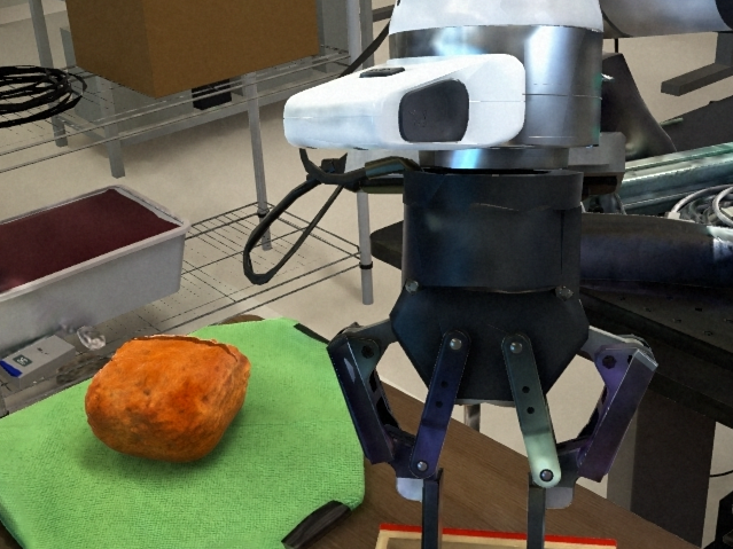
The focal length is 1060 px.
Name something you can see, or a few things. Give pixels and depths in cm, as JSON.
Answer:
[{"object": "orange rounded block", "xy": [184, 400], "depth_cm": 70.0}]

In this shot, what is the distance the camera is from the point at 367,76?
0.413m

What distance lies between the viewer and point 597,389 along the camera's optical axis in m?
2.052

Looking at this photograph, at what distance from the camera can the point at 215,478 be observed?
0.709 meters

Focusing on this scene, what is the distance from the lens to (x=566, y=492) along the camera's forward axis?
459 millimetres

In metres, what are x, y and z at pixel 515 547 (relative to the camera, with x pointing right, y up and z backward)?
(0.071, -0.131, -0.510)

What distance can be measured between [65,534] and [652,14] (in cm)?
45.8

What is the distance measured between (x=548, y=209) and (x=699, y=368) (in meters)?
0.372

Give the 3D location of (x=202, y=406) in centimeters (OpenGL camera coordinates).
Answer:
(-11.0, -8.8, -70.3)

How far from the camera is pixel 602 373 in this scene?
44.4 cm

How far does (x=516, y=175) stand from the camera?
16.46 inches

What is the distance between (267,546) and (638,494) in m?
0.402

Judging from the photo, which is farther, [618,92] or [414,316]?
[618,92]

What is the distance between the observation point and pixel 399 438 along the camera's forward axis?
470mm

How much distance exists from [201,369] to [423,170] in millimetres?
309

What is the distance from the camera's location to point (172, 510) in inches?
26.76

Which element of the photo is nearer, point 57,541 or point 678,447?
point 57,541

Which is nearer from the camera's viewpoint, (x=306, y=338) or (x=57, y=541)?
(x=57, y=541)
